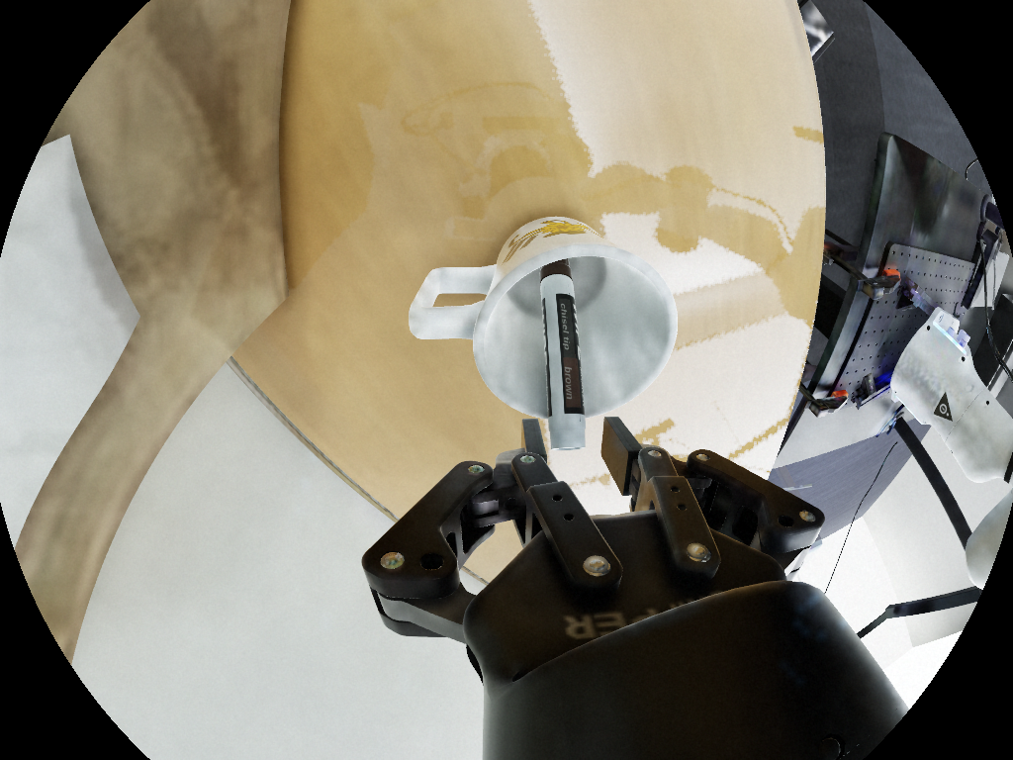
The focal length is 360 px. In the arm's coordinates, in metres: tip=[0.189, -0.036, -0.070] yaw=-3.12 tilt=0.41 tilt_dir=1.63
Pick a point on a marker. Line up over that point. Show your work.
Marker: at (559, 389)
Where the gripper would land: (564, 408)
Offset right in the picture ≈ -0.006 m
Offset up in the picture ≈ 0.018 m
Picture right, in the arm's axes = (cos(yaw), sin(yaw)) = (cos(-3.12), sin(-3.12)) = (-1.000, -0.022)
Picture up, in the arm's axes = (-sin(yaw), cos(yaw)) = (0.022, -1.000)
Move = offset right × picture right + offset up × picture up = -0.006 × (-1.000, -0.022) + 0.018 × (0.022, -1.000) = (0.006, -0.018) m
Goal = tip + move = (0.189, -0.036) + (0.006, -0.018) = (0.195, -0.054) m
Length of the move = √(0.006² + (-0.018)²) = 0.019 m
Already lined up (within 0.02 m)? 0.019 < 0.02, so yes
